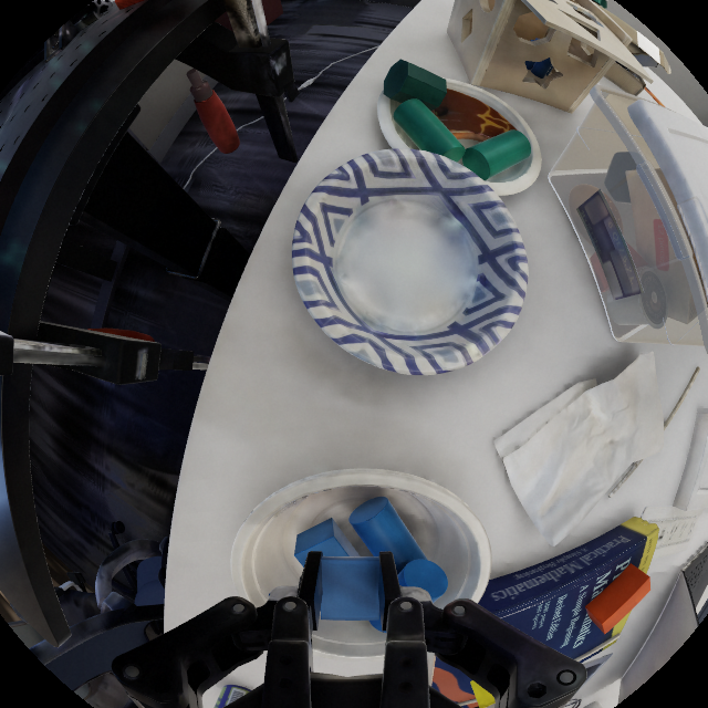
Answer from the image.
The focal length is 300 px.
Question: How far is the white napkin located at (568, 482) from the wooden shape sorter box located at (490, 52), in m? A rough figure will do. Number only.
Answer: 0.39

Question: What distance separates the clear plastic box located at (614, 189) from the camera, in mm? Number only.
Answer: 134

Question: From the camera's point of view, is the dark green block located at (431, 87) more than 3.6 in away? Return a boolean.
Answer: True

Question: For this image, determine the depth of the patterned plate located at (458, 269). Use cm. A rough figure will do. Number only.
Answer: 20

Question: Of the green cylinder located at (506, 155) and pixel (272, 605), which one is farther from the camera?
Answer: green cylinder located at (506, 155)

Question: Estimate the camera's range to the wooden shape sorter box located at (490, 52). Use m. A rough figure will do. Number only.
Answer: 0.16

